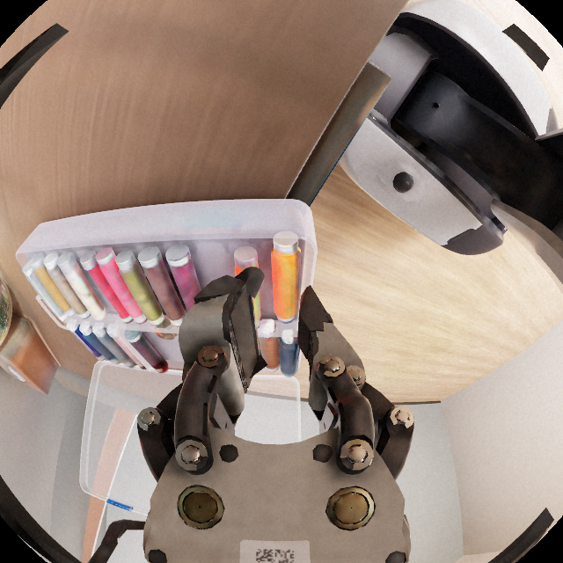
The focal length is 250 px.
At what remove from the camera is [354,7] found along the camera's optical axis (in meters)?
0.063

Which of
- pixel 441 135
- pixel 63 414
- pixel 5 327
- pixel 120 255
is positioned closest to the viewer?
pixel 120 255

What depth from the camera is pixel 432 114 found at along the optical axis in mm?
435

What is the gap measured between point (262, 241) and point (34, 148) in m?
0.180

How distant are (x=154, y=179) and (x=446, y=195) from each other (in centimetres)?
59.6

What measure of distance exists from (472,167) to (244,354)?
60.8 centimetres

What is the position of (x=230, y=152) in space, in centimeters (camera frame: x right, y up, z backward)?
(-2.7, 6.9, -12.2)

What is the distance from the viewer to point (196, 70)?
0.088m

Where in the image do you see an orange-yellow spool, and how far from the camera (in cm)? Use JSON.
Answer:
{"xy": [286, 277], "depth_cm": 12.8}

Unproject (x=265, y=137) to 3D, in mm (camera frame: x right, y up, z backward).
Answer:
(-8, 75, -116)

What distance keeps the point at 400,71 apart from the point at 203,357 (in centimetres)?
66.8

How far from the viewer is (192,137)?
114 mm

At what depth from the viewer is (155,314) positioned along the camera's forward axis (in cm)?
15.9

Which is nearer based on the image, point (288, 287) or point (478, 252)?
point (288, 287)

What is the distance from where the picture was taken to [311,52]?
0.273 feet

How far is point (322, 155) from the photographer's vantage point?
142 millimetres

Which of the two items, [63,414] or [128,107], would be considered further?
[63,414]

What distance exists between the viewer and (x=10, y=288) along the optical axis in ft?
0.648
